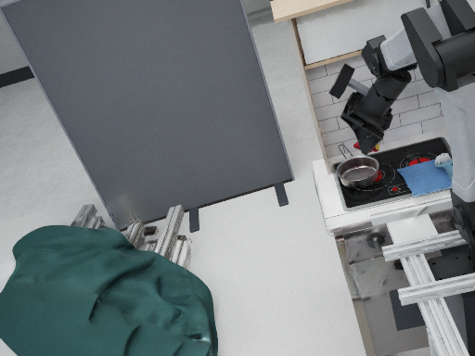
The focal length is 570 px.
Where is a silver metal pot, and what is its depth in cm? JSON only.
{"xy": [357, 173], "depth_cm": 136.3}
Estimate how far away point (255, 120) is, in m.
2.183
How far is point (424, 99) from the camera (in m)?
1.374
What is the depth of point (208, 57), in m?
2.027
